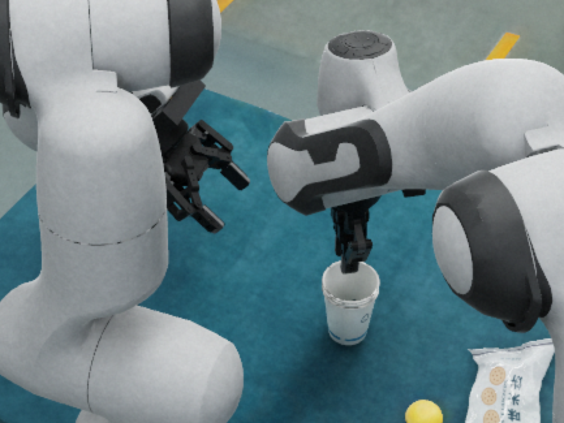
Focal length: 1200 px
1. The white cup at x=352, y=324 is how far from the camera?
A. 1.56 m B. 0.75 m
A. 1.56 m
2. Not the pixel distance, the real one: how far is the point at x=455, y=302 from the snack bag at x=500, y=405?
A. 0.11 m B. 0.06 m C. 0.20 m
C. 0.20 m
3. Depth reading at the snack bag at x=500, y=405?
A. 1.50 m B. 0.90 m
A. 1.50 m
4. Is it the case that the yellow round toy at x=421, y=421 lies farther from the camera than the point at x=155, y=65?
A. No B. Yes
B. Yes
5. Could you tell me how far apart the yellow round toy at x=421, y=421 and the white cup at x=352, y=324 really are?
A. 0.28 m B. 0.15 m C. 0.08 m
B. 0.15 m
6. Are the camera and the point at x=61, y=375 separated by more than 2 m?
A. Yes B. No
B. No
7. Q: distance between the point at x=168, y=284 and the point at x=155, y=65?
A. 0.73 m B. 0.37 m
A. 0.73 m
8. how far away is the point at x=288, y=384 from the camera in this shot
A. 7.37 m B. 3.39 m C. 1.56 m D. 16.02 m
C. 1.56 m
